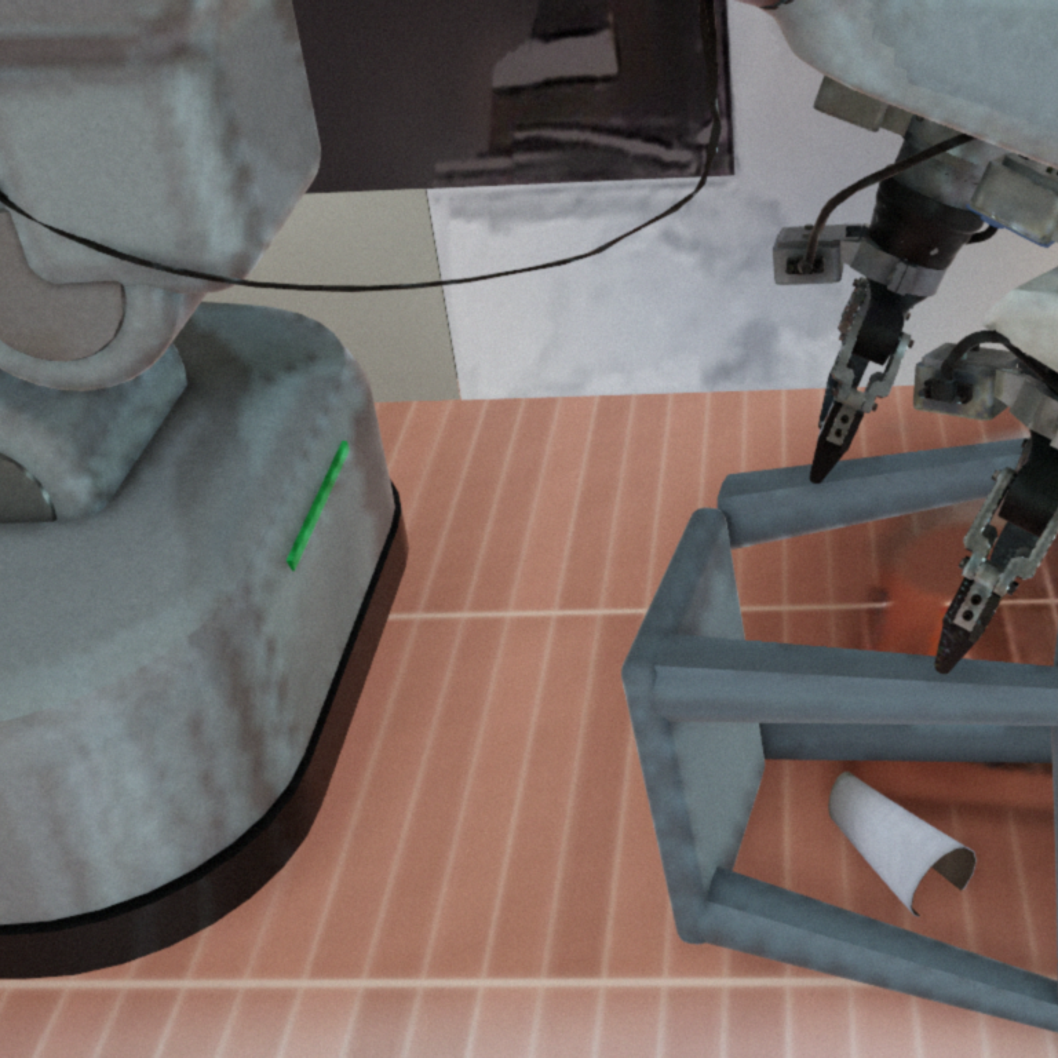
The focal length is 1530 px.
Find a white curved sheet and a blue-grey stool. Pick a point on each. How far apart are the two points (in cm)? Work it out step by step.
White curved sheet: pixel (898, 836), depth ≈ 104.0 cm
Blue-grey stool: pixel (690, 762), depth ≈ 95.6 cm
Offset in the image plane ≈ 15.5 cm
Depth offset = 104.0 − 95.6 = 8.4 cm
Total distance = √(offset in the image plane² + depth offset²) = √(15.5² + 8.4²) = 17.6 cm
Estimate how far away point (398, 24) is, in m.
1.45
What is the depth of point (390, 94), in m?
1.49
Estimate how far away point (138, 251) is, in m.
0.88
